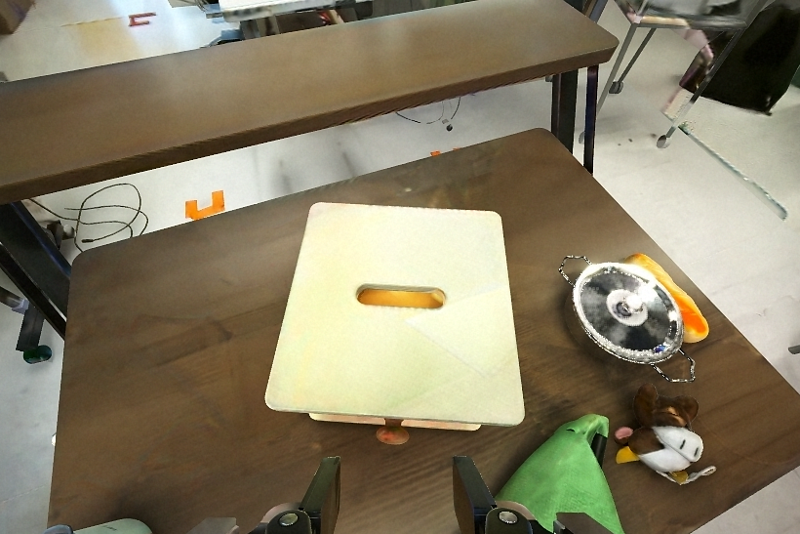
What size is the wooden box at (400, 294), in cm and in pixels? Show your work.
Physical span: about 16.8 cm
Edge pixels: (393, 443), (405, 207)
Span in pixels = sqrt((405 - 393)^2 + (443 - 207)^2) = 236 px
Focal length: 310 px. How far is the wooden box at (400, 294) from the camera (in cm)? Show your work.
Distance from the camera = focal length * physical span / span in pixels = 310 * 16.8 / 236 = 22.1 cm
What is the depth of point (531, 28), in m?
0.343
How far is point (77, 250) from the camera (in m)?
1.166
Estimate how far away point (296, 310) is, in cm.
20.2
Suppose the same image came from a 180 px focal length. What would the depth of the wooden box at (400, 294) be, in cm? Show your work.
Distance from the camera = focal length * physical span / span in pixels = 180 * 16.8 / 236 = 12.8 cm
